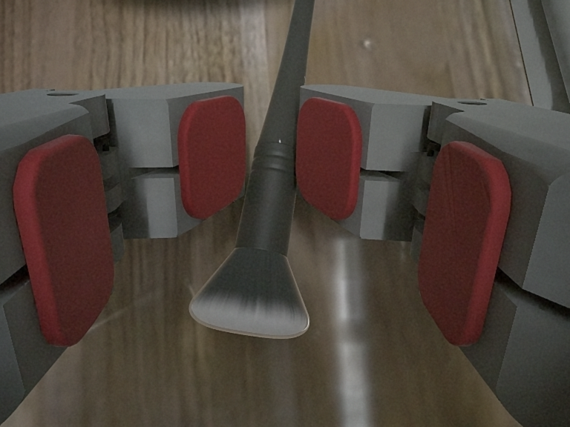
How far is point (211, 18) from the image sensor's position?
19.8 centimetres

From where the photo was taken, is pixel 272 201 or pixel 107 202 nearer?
pixel 107 202

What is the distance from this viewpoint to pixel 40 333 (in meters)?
0.061

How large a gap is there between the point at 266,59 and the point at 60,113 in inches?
5.42

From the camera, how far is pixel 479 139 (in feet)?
0.212

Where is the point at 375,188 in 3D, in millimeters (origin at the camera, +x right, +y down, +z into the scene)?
(22, -6, 105)

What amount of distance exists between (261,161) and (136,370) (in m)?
0.095

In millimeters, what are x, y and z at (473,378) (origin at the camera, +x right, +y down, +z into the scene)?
(69, 61, 159)

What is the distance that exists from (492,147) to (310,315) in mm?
119

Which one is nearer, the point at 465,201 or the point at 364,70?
the point at 465,201

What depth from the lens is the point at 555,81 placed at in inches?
18.11

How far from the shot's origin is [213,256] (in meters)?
0.174

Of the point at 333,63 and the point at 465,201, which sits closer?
the point at 465,201

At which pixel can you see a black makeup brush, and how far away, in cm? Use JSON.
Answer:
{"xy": [266, 299], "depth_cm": 12.1}

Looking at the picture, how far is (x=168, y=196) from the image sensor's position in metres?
0.105

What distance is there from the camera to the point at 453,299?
6.8 cm

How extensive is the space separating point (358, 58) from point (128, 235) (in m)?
0.131

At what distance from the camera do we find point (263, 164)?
0.142m
